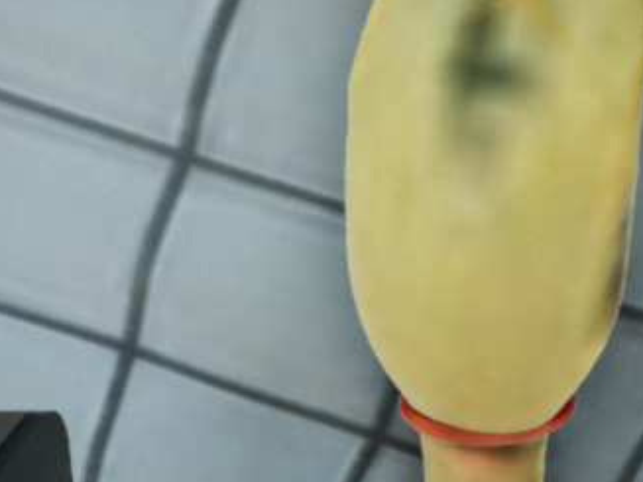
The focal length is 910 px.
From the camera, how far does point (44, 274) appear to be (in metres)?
0.160

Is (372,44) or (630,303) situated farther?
(630,303)

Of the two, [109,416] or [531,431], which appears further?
[109,416]

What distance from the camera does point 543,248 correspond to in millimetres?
117

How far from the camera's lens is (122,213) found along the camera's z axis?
0.155m

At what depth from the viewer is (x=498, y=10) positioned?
116 millimetres

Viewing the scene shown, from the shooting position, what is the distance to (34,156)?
0.153 metres

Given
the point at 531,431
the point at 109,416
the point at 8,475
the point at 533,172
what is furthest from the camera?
the point at 109,416

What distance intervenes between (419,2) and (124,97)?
0.056m

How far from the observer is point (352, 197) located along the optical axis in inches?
5.08

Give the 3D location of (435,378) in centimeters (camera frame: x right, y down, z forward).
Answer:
(1.6, 2.0, 13.0)

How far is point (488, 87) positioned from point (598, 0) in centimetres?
1.8

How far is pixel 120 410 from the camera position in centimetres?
16.8

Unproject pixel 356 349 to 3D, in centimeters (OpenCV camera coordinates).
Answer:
(0.6, 1.9, 15.9)

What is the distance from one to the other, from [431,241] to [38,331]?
0.265ft

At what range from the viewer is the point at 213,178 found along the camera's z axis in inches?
6.02

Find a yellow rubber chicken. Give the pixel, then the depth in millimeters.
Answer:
(480, 61), 114 millimeters
